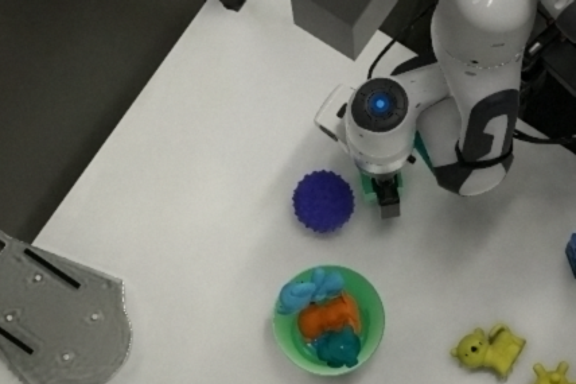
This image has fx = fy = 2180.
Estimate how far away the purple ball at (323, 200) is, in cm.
295.4
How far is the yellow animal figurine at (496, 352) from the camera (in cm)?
290.7
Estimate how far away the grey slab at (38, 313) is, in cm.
303.0
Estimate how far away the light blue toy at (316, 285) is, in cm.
300.6
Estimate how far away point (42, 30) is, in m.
3.929
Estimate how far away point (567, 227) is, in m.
2.994
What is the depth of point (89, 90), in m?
3.893
